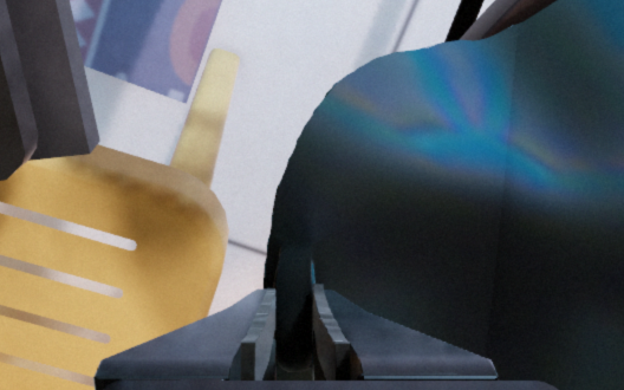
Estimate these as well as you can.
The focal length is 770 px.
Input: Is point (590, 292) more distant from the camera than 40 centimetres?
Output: nope
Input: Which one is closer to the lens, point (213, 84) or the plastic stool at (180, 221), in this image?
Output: plastic stool at (180, 221)
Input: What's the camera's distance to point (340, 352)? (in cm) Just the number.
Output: 13.0
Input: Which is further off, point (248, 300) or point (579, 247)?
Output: point (579, 247)
